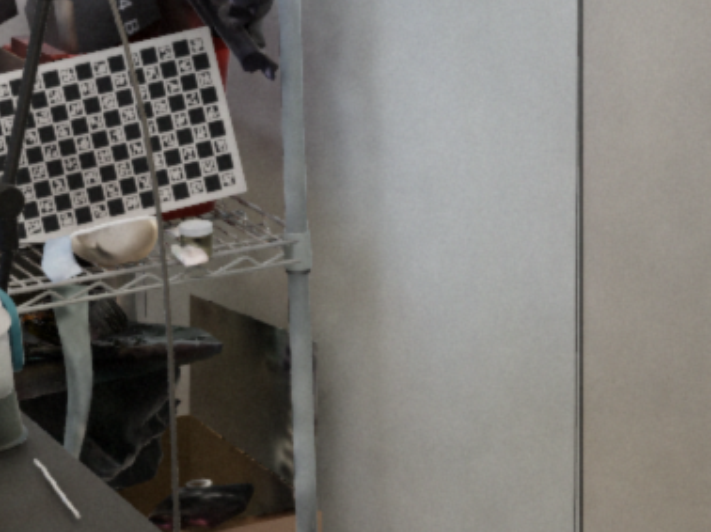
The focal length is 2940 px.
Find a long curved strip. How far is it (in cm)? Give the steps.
Position in the image: (68, 324)
Edges: (70, 304), (80, 450)
Size in pixels = sqrt((80 - 70)^2 + (450 - 304)^2) = 146 px
Actual size: about 16.8 cm
Depth = focal length * actual size / size in pixels = 2940 * 16.8 / 146 = 338.3 cm
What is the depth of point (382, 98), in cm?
338.6
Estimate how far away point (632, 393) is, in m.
2.980
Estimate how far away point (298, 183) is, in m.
3.386
